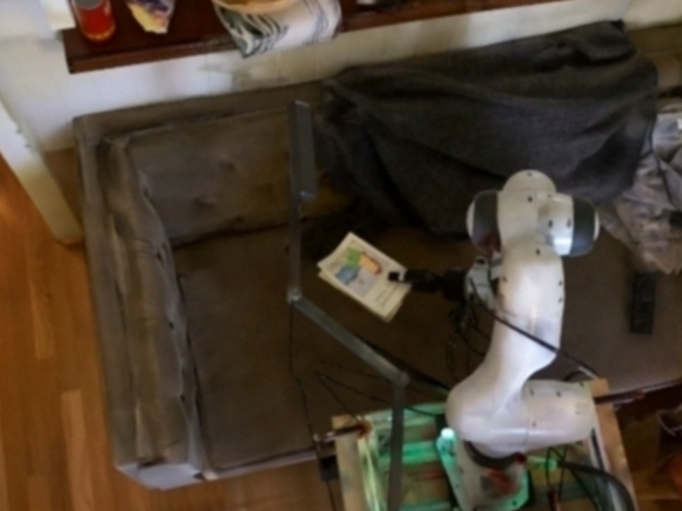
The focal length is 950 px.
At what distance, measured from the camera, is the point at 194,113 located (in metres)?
2.24

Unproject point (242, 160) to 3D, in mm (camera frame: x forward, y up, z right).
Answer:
(2257, 227, -233)

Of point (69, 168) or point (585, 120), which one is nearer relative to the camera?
point (585, 120)

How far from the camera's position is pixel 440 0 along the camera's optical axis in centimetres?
194.7

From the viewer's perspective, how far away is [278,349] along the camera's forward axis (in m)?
2.33

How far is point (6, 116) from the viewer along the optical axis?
6.840 feet

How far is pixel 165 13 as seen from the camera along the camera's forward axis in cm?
182.7

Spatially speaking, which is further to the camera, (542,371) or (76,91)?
(542,371)

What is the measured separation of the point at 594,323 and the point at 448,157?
1.840ft

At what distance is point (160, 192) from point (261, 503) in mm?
940

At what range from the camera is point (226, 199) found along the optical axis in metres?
2.34

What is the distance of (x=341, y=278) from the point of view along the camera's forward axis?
7.104 feet

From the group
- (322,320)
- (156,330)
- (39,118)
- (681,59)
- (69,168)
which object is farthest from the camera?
(69,168)

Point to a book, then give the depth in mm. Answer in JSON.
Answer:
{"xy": [354, 276], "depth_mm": 2169}

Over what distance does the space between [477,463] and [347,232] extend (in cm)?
74.9

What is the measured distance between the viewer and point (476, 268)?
2.10 metres

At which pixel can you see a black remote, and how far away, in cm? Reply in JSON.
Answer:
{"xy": [641, 298], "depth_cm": 239.6}

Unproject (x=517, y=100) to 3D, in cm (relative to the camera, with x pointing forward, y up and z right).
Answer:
(226.6, 37.0, 42.2)

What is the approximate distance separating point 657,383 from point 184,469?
3.880ft
